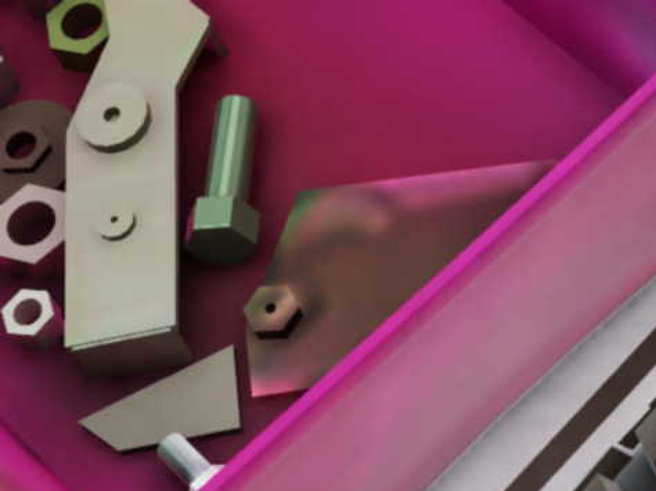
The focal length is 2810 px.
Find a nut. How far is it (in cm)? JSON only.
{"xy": [50, 322], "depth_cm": 48.4}
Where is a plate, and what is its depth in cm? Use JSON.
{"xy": [162, 414], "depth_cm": 47.4}
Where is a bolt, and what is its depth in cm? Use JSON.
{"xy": [229, 210], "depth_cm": 47.8}
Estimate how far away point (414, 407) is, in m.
0.426
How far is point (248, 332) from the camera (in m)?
0.477
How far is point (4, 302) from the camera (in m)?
0.495
